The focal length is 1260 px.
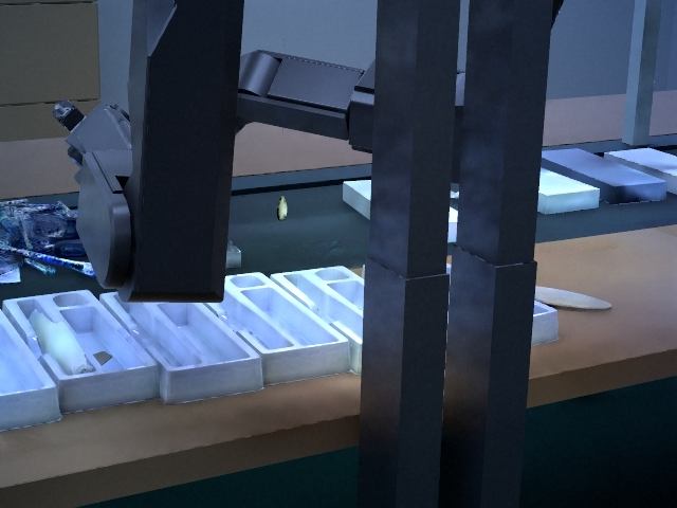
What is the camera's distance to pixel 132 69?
3.539ft

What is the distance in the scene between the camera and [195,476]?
1183 mm

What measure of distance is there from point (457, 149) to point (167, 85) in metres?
0.480

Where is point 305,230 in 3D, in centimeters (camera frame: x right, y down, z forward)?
(-5.0, -3.6, 190.9)

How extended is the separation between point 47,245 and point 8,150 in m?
0.602

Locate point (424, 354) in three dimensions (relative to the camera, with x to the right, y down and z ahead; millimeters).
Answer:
(77, 89, 1128)

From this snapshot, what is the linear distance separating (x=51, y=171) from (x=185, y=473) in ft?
3.628

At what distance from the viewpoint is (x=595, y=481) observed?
8.991 feet

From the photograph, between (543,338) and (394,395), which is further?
(543,338)

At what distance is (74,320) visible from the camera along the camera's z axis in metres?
1.424

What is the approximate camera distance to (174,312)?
1.453 meters

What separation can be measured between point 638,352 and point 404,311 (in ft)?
1.423

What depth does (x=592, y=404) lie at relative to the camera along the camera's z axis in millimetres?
3127

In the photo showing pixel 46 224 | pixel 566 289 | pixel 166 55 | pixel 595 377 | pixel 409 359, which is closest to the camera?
pixel 166 55

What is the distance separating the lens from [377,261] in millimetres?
1145

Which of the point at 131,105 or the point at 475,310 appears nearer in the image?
the point at 131,105

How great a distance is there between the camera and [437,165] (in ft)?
3.547
